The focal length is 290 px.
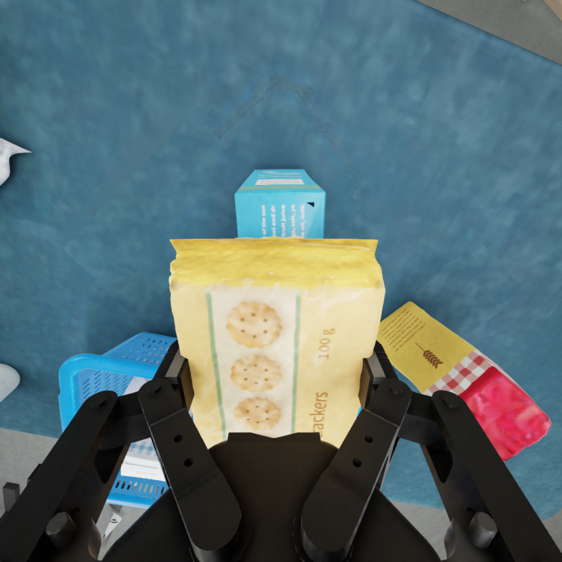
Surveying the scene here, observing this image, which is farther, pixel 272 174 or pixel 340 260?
pixel 272 174

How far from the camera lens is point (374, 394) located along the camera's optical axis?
110 mm

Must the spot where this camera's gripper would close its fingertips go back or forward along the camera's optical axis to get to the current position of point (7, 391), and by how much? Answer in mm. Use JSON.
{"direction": "forward", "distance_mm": 257}

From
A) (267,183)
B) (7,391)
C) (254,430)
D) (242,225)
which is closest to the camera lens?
(254,430)

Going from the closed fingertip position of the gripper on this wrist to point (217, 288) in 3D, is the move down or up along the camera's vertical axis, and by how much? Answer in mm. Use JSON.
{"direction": "up", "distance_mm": 29}

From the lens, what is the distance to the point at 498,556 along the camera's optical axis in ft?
0.235

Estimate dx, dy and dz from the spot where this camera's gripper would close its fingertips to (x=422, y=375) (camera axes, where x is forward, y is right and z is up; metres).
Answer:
(0.135, 0.149, -0.066)

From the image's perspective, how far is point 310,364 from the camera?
0.424ft

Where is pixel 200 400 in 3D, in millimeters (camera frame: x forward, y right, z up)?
(140, -39, -59)

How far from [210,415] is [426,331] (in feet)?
0.908

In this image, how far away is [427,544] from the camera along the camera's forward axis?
71 mm

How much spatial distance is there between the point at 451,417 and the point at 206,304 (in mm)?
100

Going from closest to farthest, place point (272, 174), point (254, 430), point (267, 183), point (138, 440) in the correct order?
point (138, 440) < point (254, 430) < point (267, 183) < point (272, 174)

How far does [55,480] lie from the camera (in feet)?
0.269

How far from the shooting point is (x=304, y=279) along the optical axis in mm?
111

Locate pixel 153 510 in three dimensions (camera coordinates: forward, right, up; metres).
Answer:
(0.077, -0.034, -0.061)

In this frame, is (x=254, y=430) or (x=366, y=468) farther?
(x=254, y=430)

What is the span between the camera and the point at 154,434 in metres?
0.089

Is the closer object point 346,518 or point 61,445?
point 346,518

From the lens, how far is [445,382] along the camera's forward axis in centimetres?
27.3

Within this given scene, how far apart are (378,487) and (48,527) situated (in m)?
0.097

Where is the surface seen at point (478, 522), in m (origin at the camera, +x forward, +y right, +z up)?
(0.073, 0.050, -0.062)

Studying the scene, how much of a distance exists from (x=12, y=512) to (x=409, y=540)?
0.102 metres

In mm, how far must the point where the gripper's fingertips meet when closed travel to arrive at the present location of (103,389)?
323

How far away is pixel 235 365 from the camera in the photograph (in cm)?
12.9

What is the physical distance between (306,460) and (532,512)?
0.195 feet
